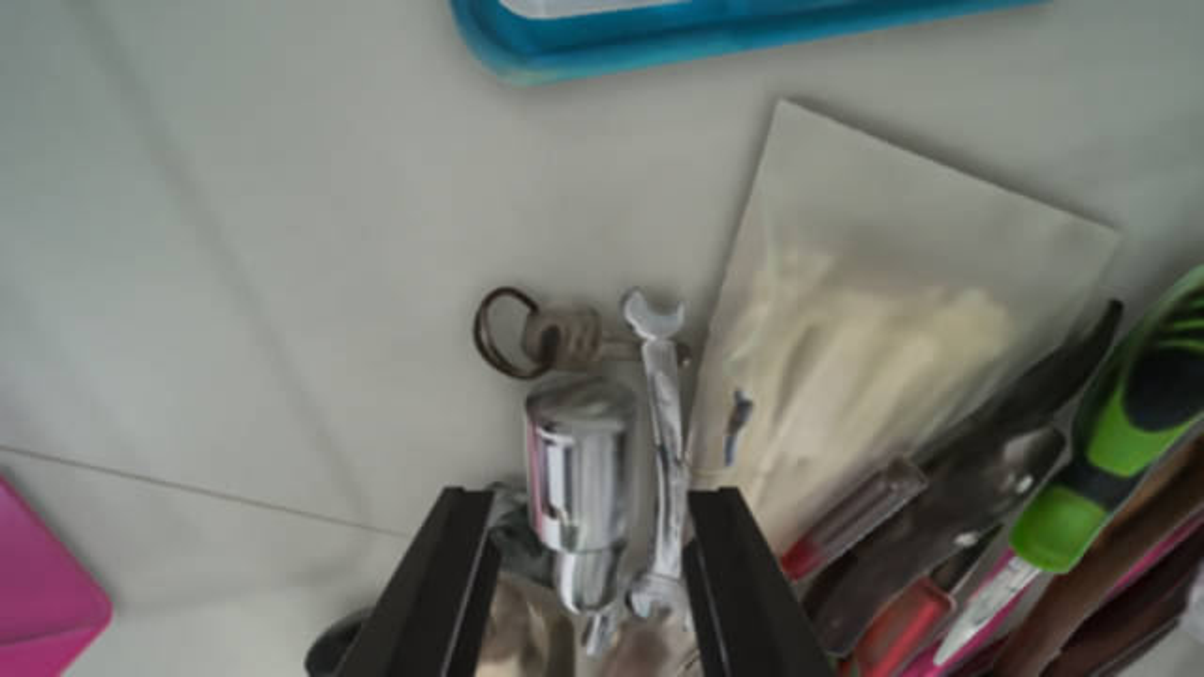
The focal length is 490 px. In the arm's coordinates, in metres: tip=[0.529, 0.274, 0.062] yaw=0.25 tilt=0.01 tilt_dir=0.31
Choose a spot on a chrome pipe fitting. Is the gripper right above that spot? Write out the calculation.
Chrome pipe fitting: at (589, 452)
Going straight down, the gripper lands at: (591, 502)
Gap right in the image: about 0.000 m
Gap up in the image: about 0.016 m
Image right, in the arm's axes = (cos(yaw), sin(yaw)) = (cos(0.25), sin(0.25)) = (0.969, 0.247)
Image up, in the arm's axes = (-sin(yaw), cos(yaw)) = (-0.247, 0.969)
Move = gap right * image right + gap up * image up = 0.000 * (0.969, 0.247) + 0.016 * (-0.247, 0.969) = (-0.004, 0.016) m
Goal = tip + move = (0.529, 0.274) + (-0.004, 0.016) = (0.525, 0.290) m
Distance to move = sqrt((-0.004)^2 + 0.016^2) = 0.016 m
Lined up (within 0.02 m)? 0.016 < 0.02, so yes
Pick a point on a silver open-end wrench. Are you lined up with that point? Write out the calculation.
Silver open-end wrench: at (633, 311)
Going straight down, the gripper lands at: (591, 502)
Gap right in the image: about 0.012 m
Gap up in the image: about 0.042 m
Image right, in the arm's axes = (cos(yaw), sin(yaw)) = (cos(0.25), sin(0.25)) = (0.969, 0.247)
Image up, in the arm's axes = (-sin(yaw), cos(yaw)) = (-0.247, 0.969)
Move = gap right * image right + gap up * image up = 0.012 * (0.969, 0.247) + 0.042 * (-0.247, 0.969) = (0.001, 0.044) m
Goal = tip + move = (0.529, 0.274) + (0.001, 0.044) = (0.530, 0.318) m
Distance to move = sqrt(0.001^2 + 0.044^2) = 0.044 m
Lined up (within 0.02 m)? 0.044 >= 0.02, so no
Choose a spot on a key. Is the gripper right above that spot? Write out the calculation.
Key: at (550, 339)
Going straight down, the gripper lands at: (591, 502)
Gap right in the image: about -0.012 m
Gap up in the image: about 0.034 m
Image right, in the arm's axes = (cos(yaw), sin(yaw)) = (cos(0.25), sin(0.25)) = (0.969, 0.247)
Image up, in the arm's axes = (-sin(yaw), cos(yaw)) = (-0.247, 0.969)
Move = gap right * image right + gap up * image up = -0.012 * (0.969, 0.247) + 0.034 * (-0.247, 0.969) = (-0.020, 0.030) m
Goal = tip + move = (0.529, 0.274) + (-0.020, 0.030) = (0.509, 0.304) m
Distance to move = sqrt((-0.020)^2 + 0.030^2) = 0.036 m
Lined up (within 0.02 m)? 0.036 >= 0.02, so no
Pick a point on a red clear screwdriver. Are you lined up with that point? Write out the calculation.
Red clear screwdriver: at (858, 506)
Going straight down, the gripper lands at: (591, 502)
Gap right in the image: about 0.079 m
Gap up in the image: about -0.014 m
Image right, in the arm's axes = (cos(yaw), sin(yaw)) = (cos(0.25), sin(0.25)) = (0.969, 0.247)
Image up, in the arm's axes = (-sin(yaw), cos(yaw)) = (-0.247, 0.969)
Move = gap right * image right + gap up * image up = 0.079 * (0.969, 0.247) + (-0.014) * (-0.247, 0.969) = (0.080, 0.006) m
Goal = tip + move = (0.529, 0.274) + (0.080, 0.006) = (0.609, 0.280) m
Distance to move = sqrt(0.080^2 + 0.006^2) = 0.080 m
Lined up (within 0.02 m)? 0.080 >= 0.02, so no
